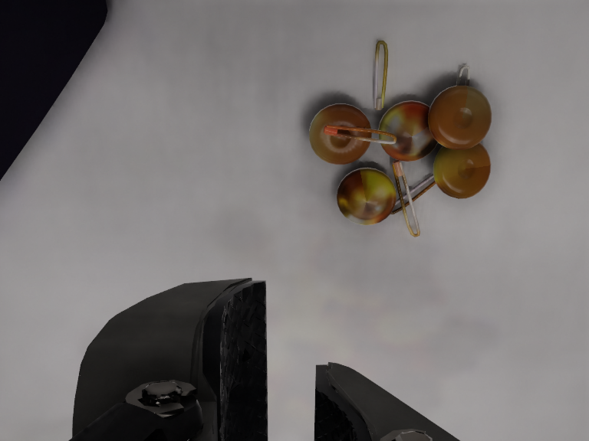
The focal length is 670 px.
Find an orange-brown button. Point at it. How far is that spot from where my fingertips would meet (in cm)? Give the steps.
Where the fingertips would meet: at (291, 390), depth: about 14.0 cm
Orange-brown button: at (330, 148), depth: about 20.8 cm
Forward = object depth - fingertip depth = 20.8 - 14.0 = 6.8 cm
Right of the fingertips: about 1.2 cm
Down from the fingertips: about -5.8 cm
Straight-line distance = sqrt(forward^2 + right^2 + down^2) = sqrt(6.8^2 + 1.2^2 + (-5.8)^2) = 9.0 cm
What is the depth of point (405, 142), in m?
0.21
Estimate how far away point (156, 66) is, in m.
0.21
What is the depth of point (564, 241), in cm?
23.2
